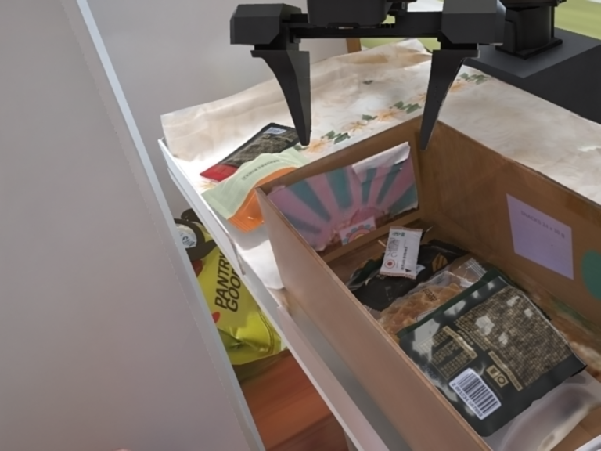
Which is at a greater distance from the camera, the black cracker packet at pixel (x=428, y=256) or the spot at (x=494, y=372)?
the black cracker packet at pixel (x=428, y=256)
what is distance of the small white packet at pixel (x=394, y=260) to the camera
19.4 inches
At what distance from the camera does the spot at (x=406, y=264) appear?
19.3 inches
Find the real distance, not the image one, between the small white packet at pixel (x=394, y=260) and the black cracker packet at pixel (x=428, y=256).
1.2 inches
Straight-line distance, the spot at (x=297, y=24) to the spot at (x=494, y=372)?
10.5 inches
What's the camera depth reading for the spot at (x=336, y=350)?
19.3 inches
